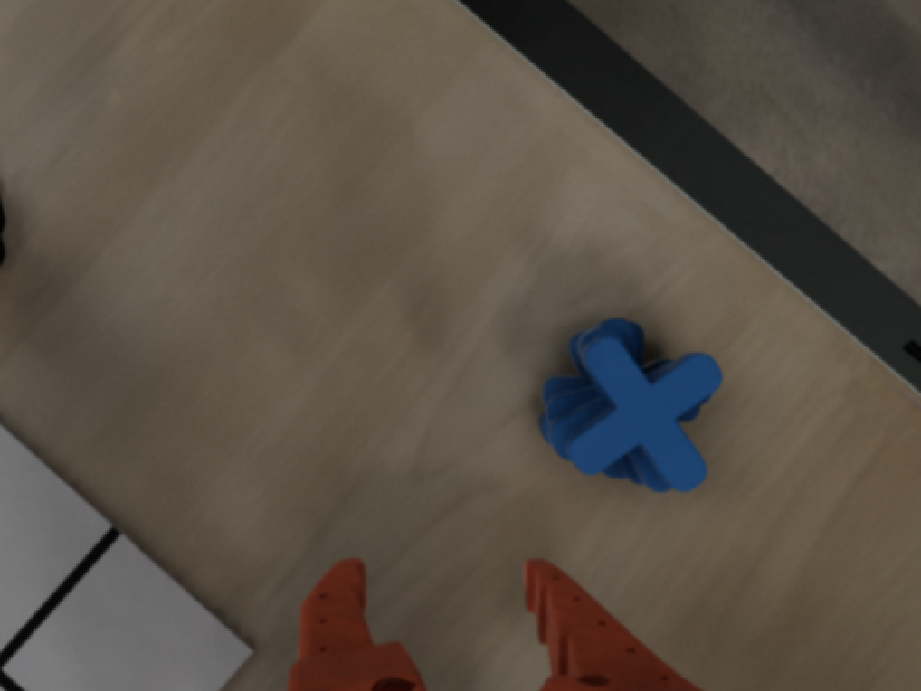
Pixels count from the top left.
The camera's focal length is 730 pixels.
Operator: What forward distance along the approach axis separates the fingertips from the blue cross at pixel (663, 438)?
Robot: 0.022m
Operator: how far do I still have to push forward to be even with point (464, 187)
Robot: 0.080m
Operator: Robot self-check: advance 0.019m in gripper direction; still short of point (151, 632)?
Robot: Yep
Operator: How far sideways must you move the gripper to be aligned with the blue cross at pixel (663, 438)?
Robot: Right by 0.056m
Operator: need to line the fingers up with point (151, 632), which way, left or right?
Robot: Left
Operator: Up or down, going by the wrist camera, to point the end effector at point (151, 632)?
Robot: Down
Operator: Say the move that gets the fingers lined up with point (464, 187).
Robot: Right by 0.001m, up by 0.092m
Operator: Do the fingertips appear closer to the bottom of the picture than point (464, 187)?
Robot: Yep
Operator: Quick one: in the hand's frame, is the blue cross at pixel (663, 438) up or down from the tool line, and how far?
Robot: Up by 0.025m
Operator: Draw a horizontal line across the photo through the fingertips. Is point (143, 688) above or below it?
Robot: Below
